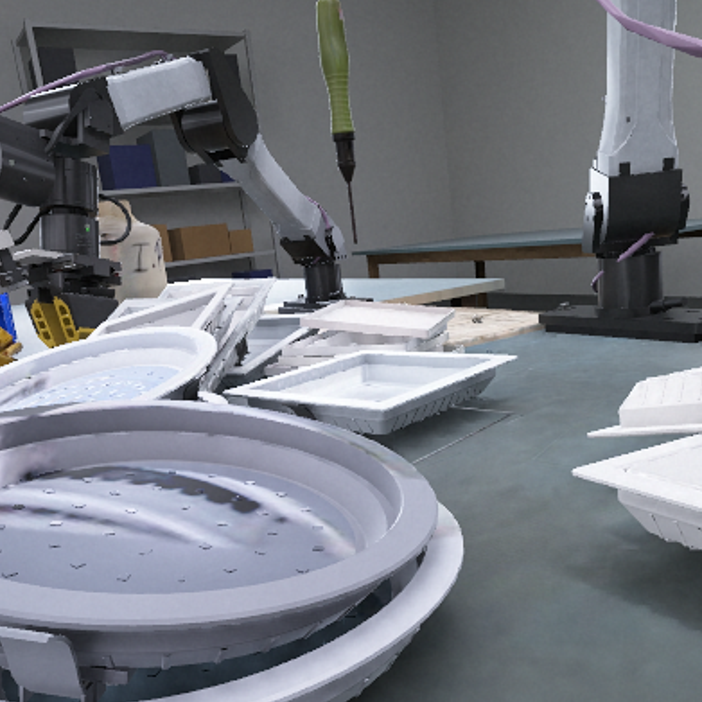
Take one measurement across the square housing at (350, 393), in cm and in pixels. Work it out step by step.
Actual size: about 17.6 cm
Edges: (223, 393), (482, 393)
Size in pixels = 482 - 223 = 259 px
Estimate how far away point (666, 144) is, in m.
0.65
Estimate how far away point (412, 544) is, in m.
0.20
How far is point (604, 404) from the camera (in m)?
0.49
